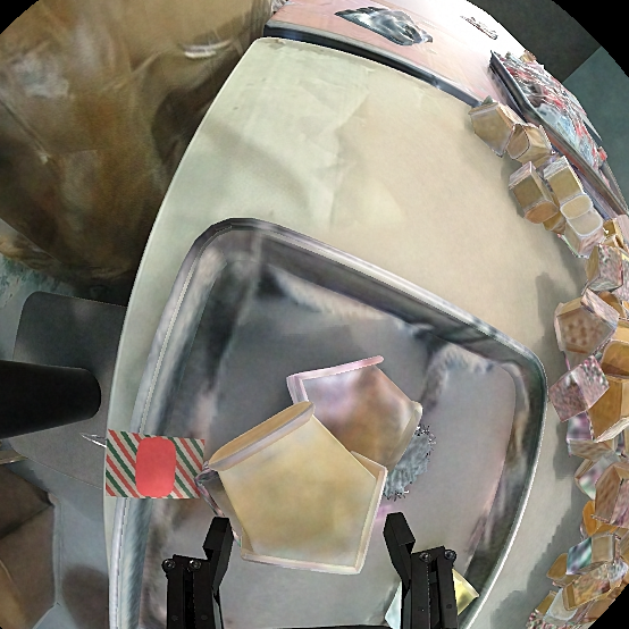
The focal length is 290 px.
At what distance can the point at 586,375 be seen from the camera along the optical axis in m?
0.199

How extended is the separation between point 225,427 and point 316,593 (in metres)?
0.165

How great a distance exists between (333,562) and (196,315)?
0.533ft

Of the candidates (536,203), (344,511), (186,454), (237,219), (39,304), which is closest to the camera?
(344,511)

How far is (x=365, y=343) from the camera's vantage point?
0.210 meters

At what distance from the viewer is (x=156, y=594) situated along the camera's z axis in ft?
0.410

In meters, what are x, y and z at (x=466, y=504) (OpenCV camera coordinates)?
(0.145, 0.173, 0.202)

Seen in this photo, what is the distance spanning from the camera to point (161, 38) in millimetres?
183

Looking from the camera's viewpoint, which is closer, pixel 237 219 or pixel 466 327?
pixel 237 219

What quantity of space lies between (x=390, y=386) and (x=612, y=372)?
0.300 meters

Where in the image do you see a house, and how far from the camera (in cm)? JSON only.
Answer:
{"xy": [287, 510], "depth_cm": 9.4}

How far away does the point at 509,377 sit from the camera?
0.239 metres

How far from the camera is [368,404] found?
15.7 centimetres

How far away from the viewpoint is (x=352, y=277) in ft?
0.638

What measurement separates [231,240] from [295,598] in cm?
28.3

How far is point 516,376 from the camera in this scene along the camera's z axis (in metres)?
0.235

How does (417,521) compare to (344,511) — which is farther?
(417,521)

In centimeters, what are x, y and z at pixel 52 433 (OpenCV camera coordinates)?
(-66.1, 29.4, 46.9)
